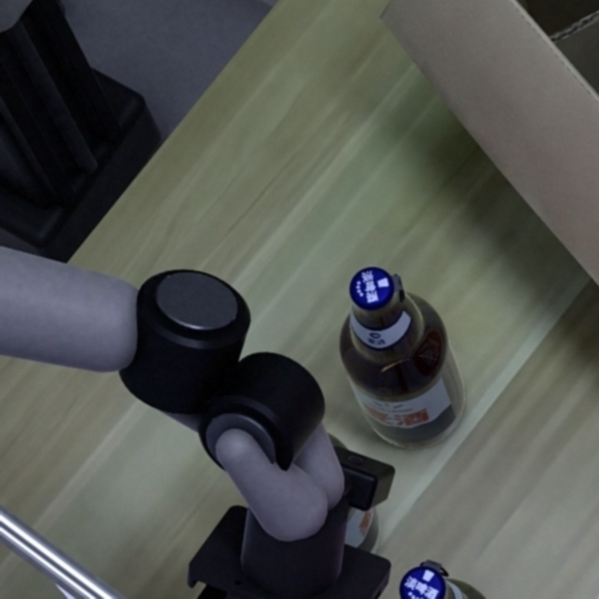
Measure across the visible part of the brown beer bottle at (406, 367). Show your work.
True span ≈ 7.0 cm
Edges: (351, 387), (453, 352)
Apparent span = √((453 - 351)² + (387 - 352)²) = 108 px
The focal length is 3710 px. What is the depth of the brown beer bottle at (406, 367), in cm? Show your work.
Distance from the camera = focal length · true span / apparent span = 3710 · 7.0 / 108 = 240.5 cm
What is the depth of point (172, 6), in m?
3.25
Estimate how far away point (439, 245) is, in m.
2.55
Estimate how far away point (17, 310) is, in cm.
201.1
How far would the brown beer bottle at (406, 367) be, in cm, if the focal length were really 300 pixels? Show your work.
Distance from the camera = focal length · true span / apparent span = 300 · 7.0 / 108 = 19.4 cm
